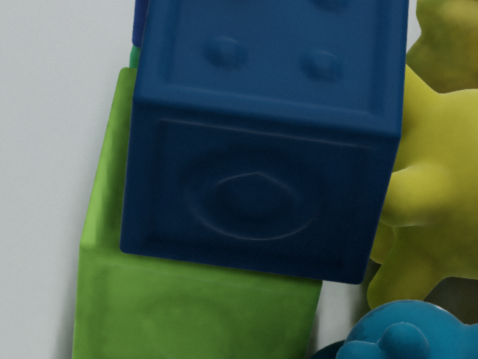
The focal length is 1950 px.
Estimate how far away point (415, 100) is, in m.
0.462
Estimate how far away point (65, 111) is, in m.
0.522
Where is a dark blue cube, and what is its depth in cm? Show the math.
Position in the image: (220, 86)
Endpoints: (135, 81), (402, 119)
Size in pixels = √((402 − 135)² + (119 − 81)²) = 270 px
Actual size ≈ 5.4 cm
Distance = focal length × actual size ÷ size in pixels = 1950 × 5.4 ÷ 270 = 39.0 cm
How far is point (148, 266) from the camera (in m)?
0.431
